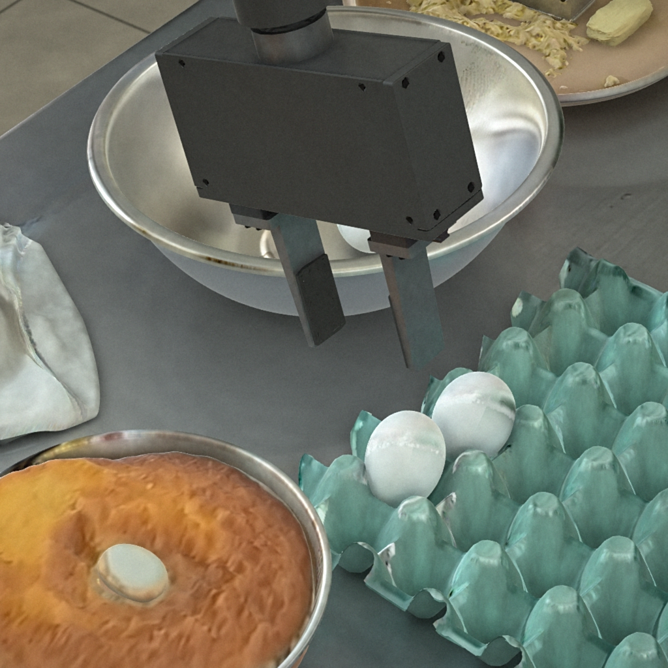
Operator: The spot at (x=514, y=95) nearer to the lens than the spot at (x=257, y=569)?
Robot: No.
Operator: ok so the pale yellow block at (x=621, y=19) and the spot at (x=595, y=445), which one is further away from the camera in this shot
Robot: I think the pale yellow block at (x=621, y=19).
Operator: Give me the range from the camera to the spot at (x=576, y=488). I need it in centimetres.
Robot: It's about 107.6 cm away.
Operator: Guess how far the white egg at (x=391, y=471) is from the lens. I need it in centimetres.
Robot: About 105.9 cm from the camera.
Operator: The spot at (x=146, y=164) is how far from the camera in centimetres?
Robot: About 127.0 cm.
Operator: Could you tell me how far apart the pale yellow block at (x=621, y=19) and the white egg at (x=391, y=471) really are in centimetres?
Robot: That's roughly 51.4 cm.
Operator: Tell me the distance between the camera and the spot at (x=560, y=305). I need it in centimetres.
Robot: Approximately 116.9 cm.
